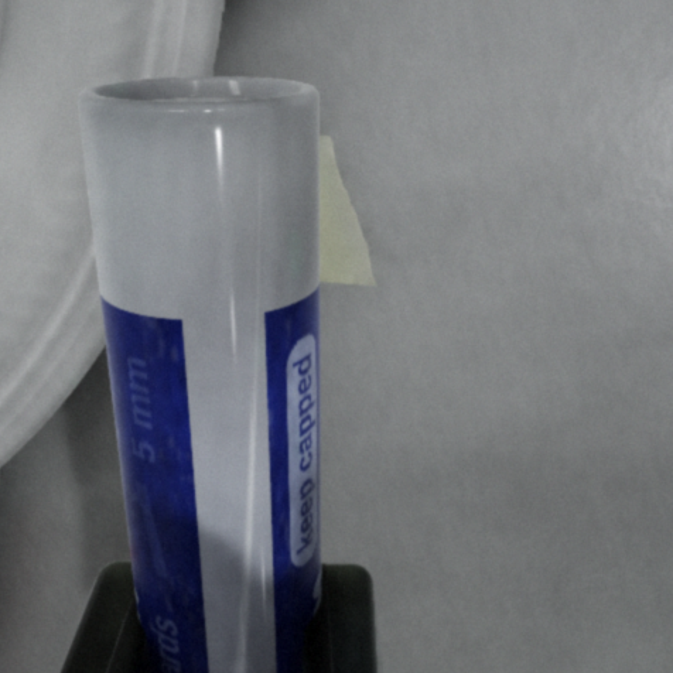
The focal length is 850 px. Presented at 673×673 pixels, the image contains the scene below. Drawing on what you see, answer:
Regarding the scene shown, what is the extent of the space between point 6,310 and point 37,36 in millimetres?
38

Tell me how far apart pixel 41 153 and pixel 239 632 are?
0.07 metres

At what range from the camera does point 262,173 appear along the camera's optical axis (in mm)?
59

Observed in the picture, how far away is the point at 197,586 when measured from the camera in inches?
2.80

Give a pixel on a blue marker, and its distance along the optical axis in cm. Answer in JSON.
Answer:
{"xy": [222, 402], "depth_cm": 6.4}

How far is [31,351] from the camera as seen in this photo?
0.384ft

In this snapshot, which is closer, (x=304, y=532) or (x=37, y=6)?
(x=304, y=532)

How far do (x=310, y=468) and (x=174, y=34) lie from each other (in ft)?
0.18

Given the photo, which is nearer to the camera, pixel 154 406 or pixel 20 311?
pixel 154 406

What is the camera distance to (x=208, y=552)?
2.74 inches

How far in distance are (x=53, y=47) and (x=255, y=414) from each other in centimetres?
7.3

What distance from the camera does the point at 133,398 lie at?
0.07m

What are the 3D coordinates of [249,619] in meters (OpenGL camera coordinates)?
(-0.007, -0.024, -0.073)

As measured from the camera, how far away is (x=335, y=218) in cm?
13.7

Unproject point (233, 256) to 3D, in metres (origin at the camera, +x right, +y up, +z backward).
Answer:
(-0.007, 0.006, -0.060)

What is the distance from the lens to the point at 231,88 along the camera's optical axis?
0.234 feet

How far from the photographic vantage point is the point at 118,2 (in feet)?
0.34
